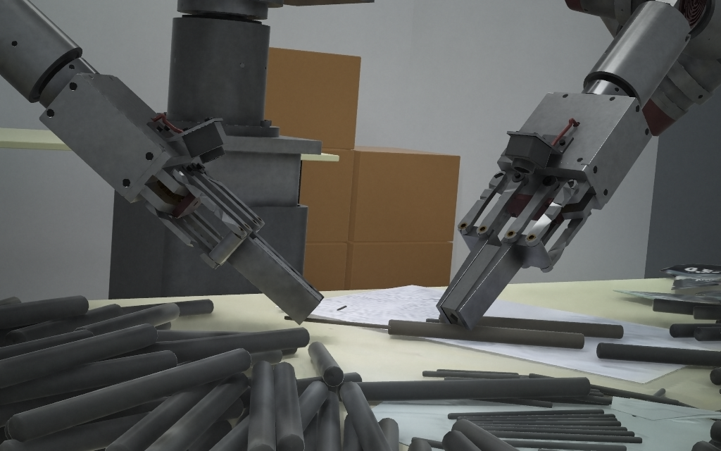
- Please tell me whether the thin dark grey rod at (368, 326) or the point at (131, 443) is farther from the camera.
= thin dark grey rod at (368, 326)
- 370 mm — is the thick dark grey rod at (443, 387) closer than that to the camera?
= No.
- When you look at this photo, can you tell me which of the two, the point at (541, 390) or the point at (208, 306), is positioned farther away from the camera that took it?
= point at (208, 306)
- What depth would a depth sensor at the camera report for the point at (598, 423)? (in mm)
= 612
